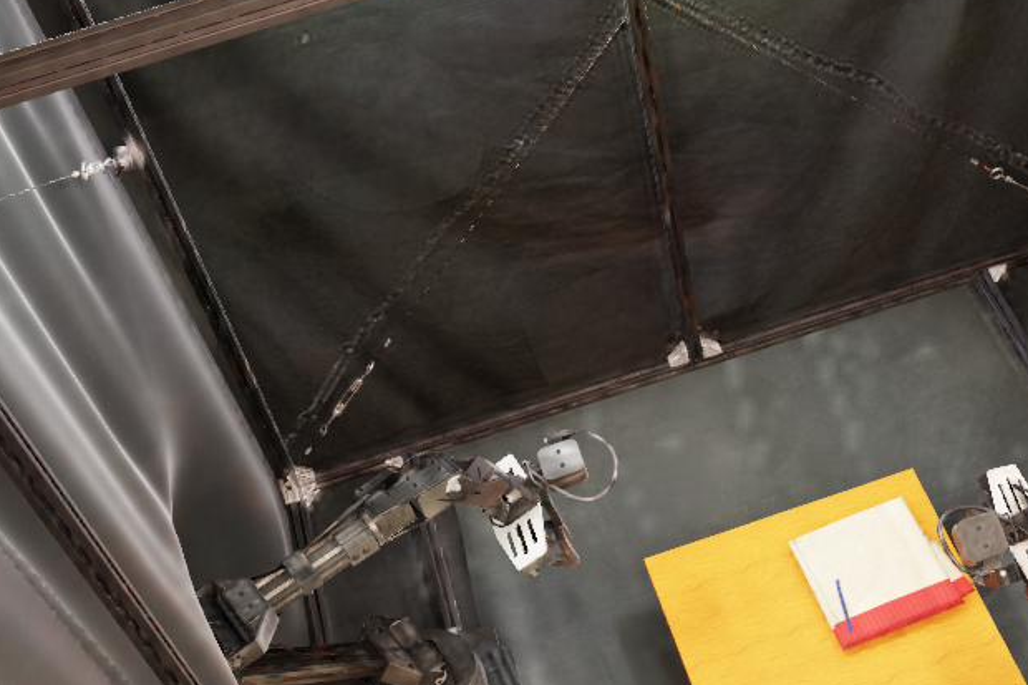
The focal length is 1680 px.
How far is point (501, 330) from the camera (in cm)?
226.5
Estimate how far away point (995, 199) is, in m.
2.345
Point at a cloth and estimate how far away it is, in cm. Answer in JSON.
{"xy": [884, 561], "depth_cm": 203.1}
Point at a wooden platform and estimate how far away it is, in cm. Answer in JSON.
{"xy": [753, 624], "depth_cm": 202.8}
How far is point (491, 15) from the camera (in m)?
1.878
